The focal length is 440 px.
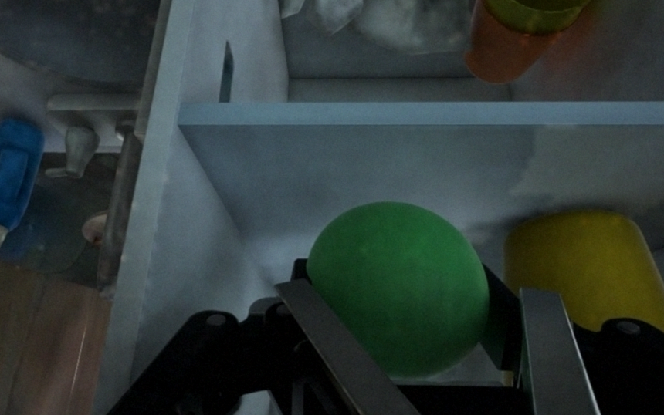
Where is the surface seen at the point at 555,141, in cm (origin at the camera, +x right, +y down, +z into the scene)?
(7.6, -2.2, 15.4)

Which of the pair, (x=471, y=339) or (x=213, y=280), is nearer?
(x=471, y=339)

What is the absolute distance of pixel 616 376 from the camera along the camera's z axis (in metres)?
0.116

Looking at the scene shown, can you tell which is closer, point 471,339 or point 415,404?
point 415,404

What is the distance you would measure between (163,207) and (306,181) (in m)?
0.066

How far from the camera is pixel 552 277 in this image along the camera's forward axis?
19.1 cm

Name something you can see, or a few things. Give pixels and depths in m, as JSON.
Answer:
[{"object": "blue bottle", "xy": [15, 170], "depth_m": 0.387}, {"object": "orange cup", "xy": [489, 49], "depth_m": 0.367}]

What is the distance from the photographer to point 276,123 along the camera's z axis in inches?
5.74

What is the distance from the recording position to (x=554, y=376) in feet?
0.277

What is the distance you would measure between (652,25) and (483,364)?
26.6cm

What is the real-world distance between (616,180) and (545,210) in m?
0.035

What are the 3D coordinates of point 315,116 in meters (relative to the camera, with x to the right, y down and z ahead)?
(-0.006, -0.030, 0.147)

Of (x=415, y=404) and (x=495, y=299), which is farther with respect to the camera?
(x=495, y=299)

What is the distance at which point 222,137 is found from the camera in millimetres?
153

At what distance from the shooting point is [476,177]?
0.179m

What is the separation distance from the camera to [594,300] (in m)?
0.179

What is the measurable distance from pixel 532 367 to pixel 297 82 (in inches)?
17.42

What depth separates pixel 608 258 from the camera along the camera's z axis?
0.610ft
